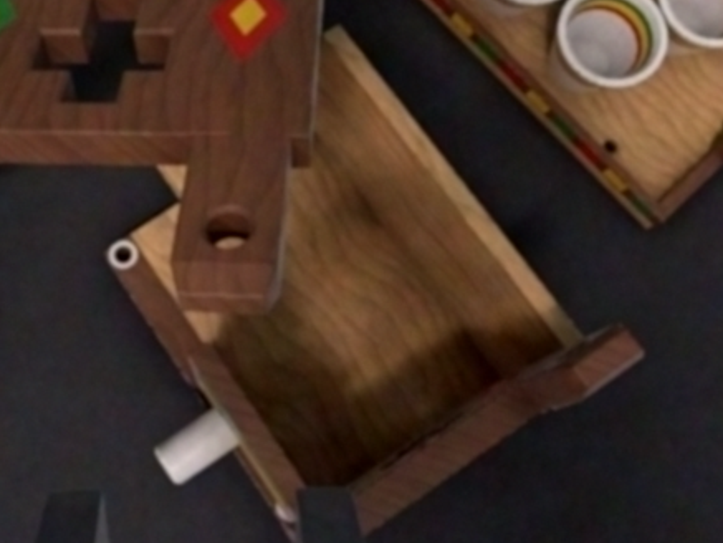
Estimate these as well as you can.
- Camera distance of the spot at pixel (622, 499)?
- 14.6 inches
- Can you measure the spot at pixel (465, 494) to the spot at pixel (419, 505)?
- 0.7 inches
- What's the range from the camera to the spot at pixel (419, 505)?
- 14.0 inches
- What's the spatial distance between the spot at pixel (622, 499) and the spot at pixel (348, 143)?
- 6.7 inches
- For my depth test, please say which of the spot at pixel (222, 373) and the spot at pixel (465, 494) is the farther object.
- the spot at pixel (465, 494)
